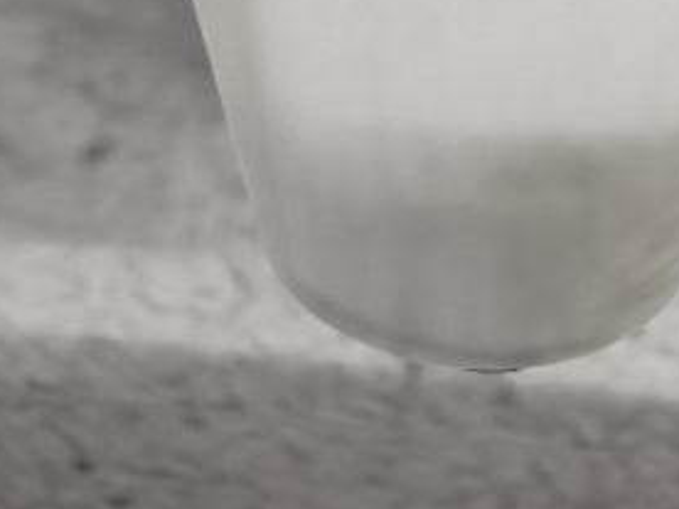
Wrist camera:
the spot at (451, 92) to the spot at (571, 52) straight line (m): 0.008
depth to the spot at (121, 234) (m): 0.175
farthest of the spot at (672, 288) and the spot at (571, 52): spot at (672, 288)
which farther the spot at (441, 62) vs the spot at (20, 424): spot at (20, 424)
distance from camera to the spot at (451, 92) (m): 0.094
